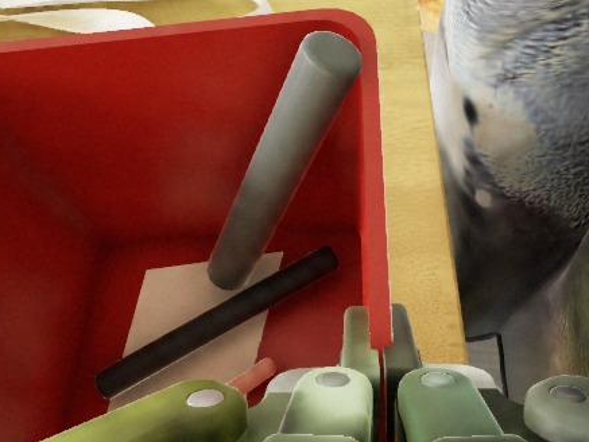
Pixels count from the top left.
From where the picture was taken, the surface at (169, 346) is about 20.8 centimeters away.
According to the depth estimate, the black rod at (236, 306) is 21.0 centimeters from the camera.
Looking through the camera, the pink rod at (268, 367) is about 20.2 centimeters away.
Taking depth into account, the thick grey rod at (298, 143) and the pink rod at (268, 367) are 8.0 centimeters apart.
